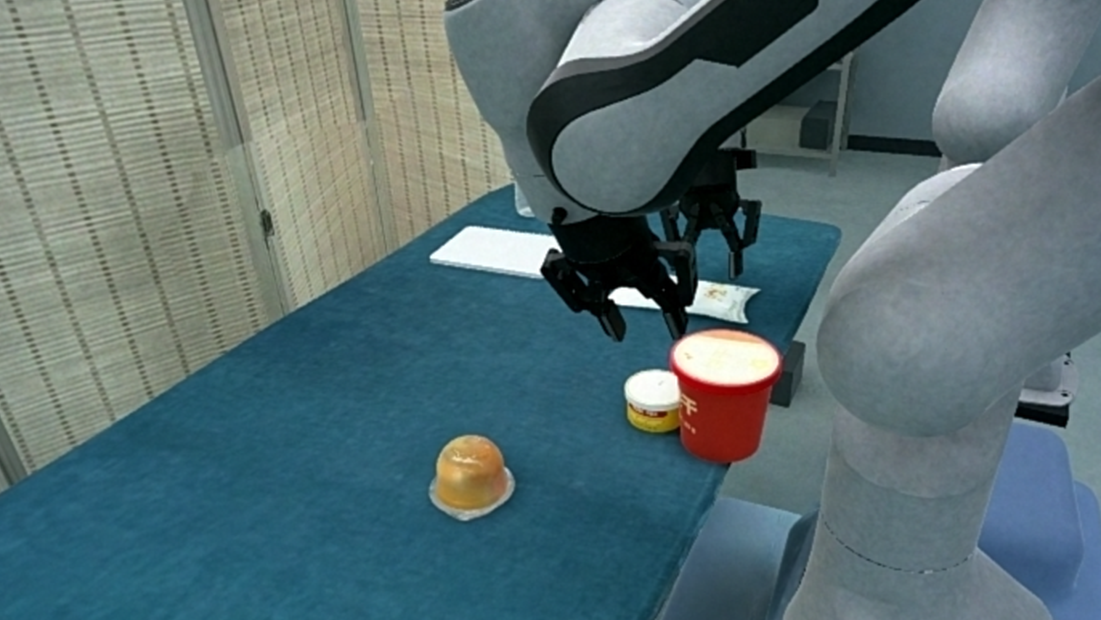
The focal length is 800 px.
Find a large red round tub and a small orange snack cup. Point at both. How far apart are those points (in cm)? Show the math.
Large red round tub: at (708, 429), depth ≈ 86.5 cm
Small orange snack cup: at (467, 473), depth ≈ 81.9 cm
Offset in the image plane ≈ 25.7 cm
Depth offset = 86.5 - 81.9 = 4.6 cm
Straight-line distance = √(offset in the image plane² + depth offset²) = √(25.7² + 4.6²) = 26.1 cm
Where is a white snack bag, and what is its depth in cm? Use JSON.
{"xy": [708, 299], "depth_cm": 118.9}
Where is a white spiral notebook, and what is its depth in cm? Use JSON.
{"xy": [503, 254], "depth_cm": 138.2}
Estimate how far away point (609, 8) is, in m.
0.469
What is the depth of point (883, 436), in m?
0.532
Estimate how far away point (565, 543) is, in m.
0.787
